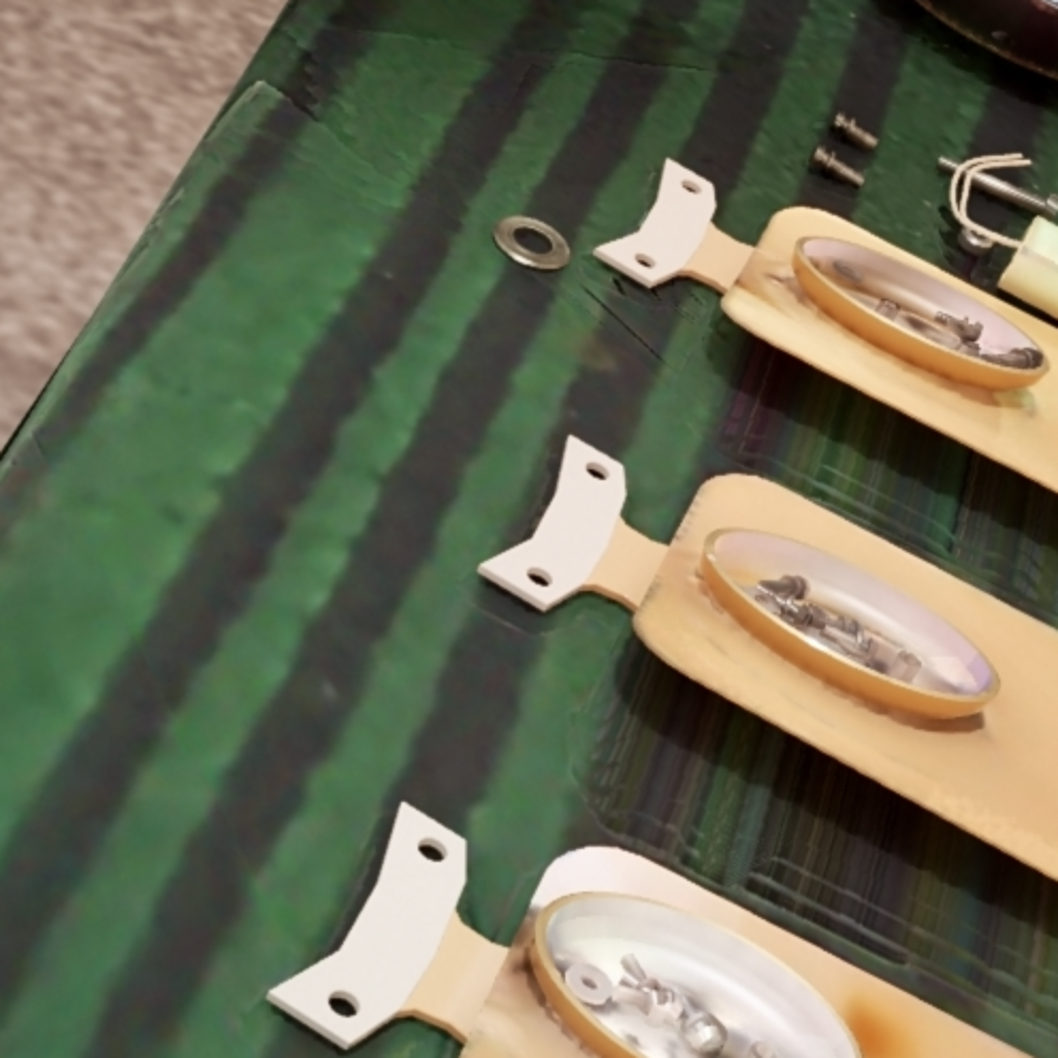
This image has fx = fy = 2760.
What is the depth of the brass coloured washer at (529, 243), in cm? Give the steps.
Actual size: about 2.5 cm
Opposite edges: (494, 226), (566, 262)
Size in pixels = sqrt((566 - 494)^2 + (262 - 226)^2) = 80 px
Depth = focal length * actual size / size in pixels = 2760 * 2.5 / 80 = 86.2 cm
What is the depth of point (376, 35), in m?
0.906
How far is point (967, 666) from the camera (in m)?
0.754
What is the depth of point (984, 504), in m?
0.839
